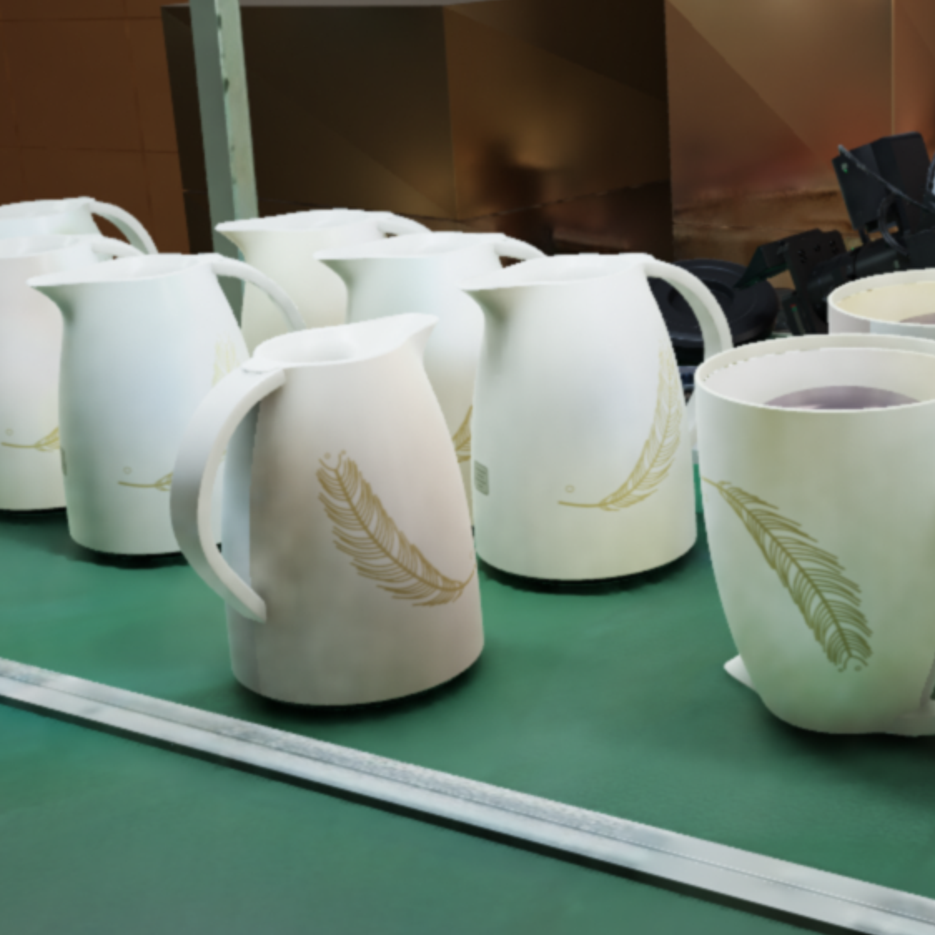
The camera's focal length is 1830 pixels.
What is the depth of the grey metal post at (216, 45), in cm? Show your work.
Physical size: about 4.2 cm
Endpoints: (194, 48), (242, 43)
Size in pixels = sqrt((242 - 194)^2 + (48 - 43)^2) = 48 px
Depth = focal length * physical size / size in pixels = 1830 * 4.2 / 48 = 160.1 cm
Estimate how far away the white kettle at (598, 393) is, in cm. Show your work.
Physical size: about 22.1 cm
Endpoints: (587, 254), (615, 582)
Size in pixels = sqrt((615 - 587)^2 + (582 - 254)^2) = 329 px
Depth = focal length * physical size / size in pixels = 1830 * 22.1 / 329 = 122.9 cm
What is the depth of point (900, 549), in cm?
90.5
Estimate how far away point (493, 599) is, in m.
1.184
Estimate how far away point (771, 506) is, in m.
0.911
